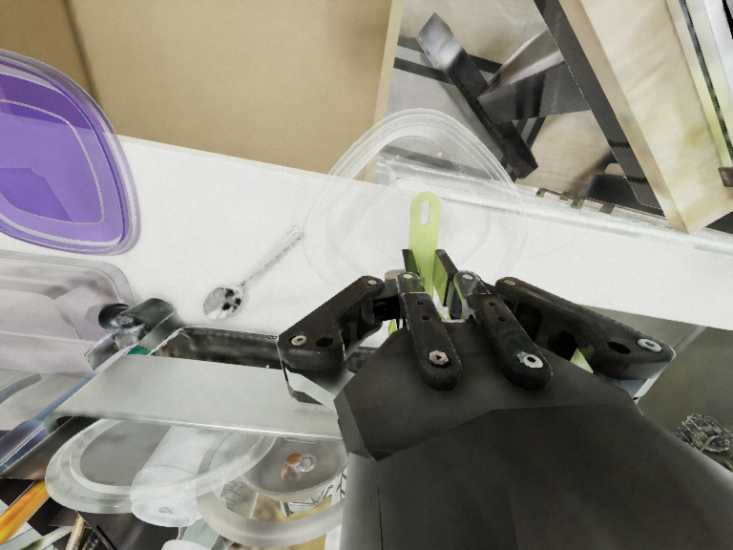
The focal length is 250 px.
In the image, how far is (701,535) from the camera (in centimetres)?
2.6

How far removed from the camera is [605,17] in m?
0.312

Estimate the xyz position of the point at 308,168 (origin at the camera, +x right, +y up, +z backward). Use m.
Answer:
(-0.097, 0.180, -0.419)

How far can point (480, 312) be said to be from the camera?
9.1 centimetres

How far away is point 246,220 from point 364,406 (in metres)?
0.243

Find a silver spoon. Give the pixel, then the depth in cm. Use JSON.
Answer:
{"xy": [216, 308], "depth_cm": 30.4}

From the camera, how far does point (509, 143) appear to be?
890 mm

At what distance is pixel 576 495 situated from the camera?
29 millimetres

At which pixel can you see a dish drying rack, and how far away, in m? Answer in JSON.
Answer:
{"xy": [110, 396], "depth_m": 0.216}

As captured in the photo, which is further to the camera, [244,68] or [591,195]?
[591,195]

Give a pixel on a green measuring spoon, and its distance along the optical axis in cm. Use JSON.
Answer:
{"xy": [421, 243], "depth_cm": 16.0}

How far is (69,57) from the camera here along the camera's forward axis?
0.346 m

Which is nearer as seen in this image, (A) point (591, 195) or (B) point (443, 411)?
(B) point (443, 411)

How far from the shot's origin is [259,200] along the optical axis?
0.805 ft

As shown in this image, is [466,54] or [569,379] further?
[466,54]

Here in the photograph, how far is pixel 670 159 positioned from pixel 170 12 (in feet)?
2.476

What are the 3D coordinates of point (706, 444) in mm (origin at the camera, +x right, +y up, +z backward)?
(686, -342, -501)

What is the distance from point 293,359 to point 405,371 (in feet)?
0.119

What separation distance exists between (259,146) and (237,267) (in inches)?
9.41

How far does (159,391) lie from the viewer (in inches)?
8.86
